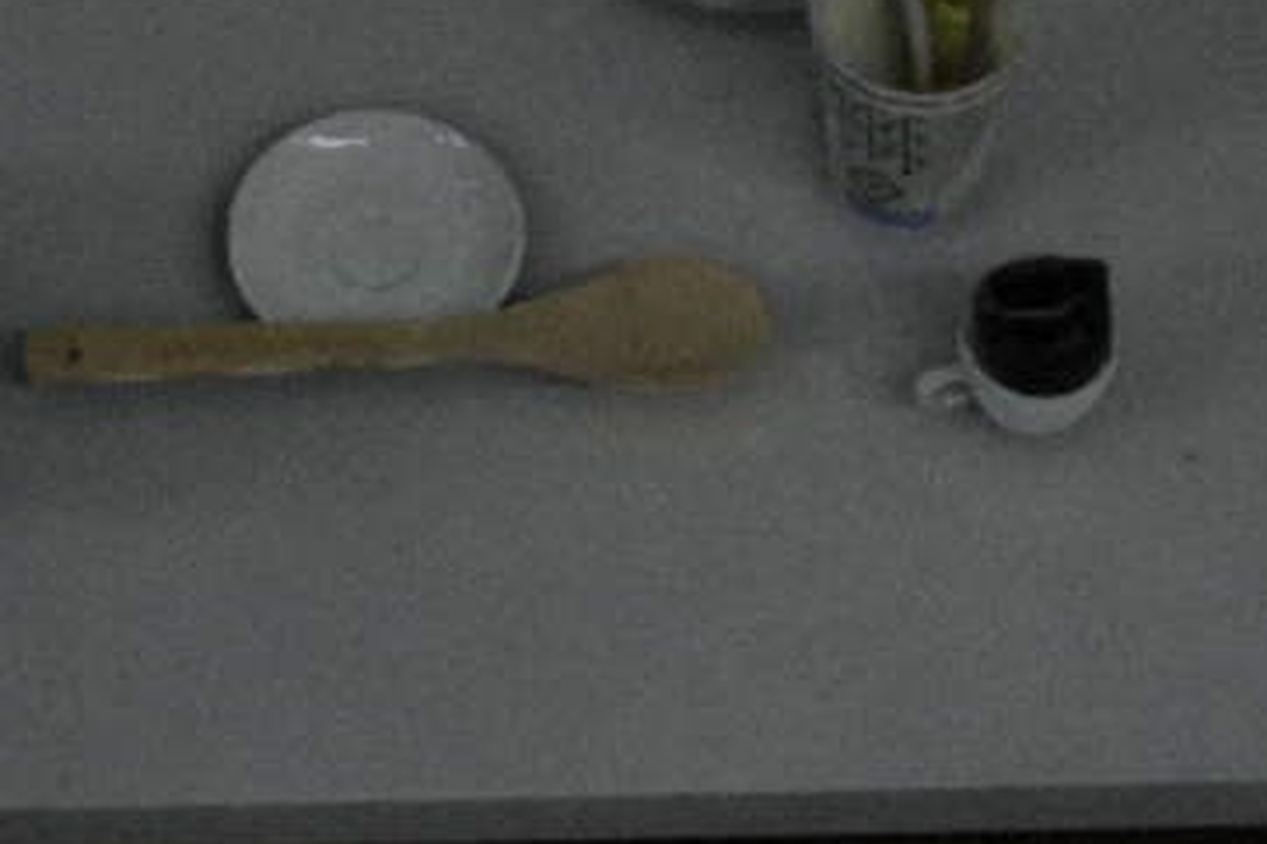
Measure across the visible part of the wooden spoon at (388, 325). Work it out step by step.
Physical size ≈ 23.9 cm
Edge pixels: (175, 325), (769, 325)
Apparent size = 769 − 175 = 594 px
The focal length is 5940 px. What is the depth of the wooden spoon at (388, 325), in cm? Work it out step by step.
Distance = focal length × physical size / apparent size = 5940 × 23.9 / 594 = 239.0 cm
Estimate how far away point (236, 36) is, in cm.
249.3
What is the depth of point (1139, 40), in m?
2.478
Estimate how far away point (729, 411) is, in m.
2.389
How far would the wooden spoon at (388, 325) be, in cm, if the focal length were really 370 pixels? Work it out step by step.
Distance = focal length × physical size / apparent size = 370 × 23.9 / 594 = 14.9 cm
